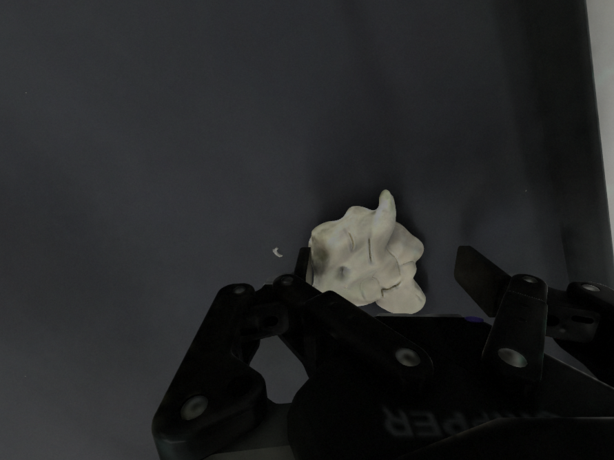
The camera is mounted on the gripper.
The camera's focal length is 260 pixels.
Prompt: Compare the depth of the spot at [386, 196] and the spot at [36, 313]. Which is farther?
Response: spot at [36, 313]

Prompt: the spot at [280, 327] vs the spot at [431, 140], which is further away
Response: spot at [431, 140]

Prompt: Okay, the spot at [397, 102] versus the spot at [101, 415]: which one's closer to the camera?
Response: spot at [397, 102]

Prompt: The spot at [63, 357] is how far from the spot at [101, 415] (centimeters)? Just the number.
Response: 6.4

Prompt: Tell me the distance from the viewpoint to the spot at [63, 357]. (Unit: centimeters) Just the number.
Response: 21.9

